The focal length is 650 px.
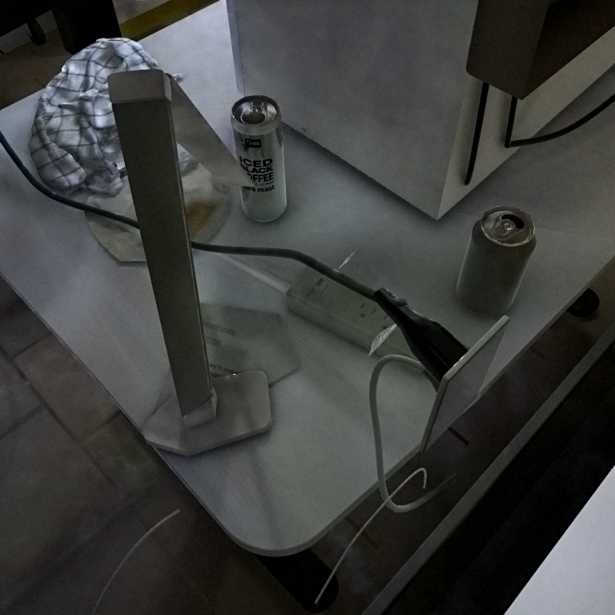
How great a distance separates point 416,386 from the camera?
697 mm

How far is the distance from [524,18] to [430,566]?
1.271 metres

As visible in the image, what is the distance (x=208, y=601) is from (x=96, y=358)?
0.758m

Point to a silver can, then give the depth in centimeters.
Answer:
[262,198], 79.9 centimeters

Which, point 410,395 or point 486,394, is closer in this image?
point 410,395

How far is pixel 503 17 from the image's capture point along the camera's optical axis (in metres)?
0.210

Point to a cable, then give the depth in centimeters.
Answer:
[355, 287], 50.5 centimeters

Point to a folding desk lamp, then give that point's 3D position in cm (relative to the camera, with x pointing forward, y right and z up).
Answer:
[195, 407], at (64.0, -10.9, -9.8)

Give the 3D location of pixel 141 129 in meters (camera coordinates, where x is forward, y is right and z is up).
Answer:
(0.408, -0.104, 0.111)

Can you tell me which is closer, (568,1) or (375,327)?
(568,1)

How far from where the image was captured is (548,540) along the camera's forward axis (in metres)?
1.333

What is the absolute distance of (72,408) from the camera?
1523 millimetres

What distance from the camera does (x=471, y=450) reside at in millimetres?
1447

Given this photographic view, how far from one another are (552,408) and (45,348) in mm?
1203

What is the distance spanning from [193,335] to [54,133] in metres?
0.535

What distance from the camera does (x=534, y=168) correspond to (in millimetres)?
887

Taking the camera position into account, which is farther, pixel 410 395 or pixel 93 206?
pixel 93 206

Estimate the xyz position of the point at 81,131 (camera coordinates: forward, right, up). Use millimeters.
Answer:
(936, -324, 252)

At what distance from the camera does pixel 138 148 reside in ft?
1.373

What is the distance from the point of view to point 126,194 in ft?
2.834
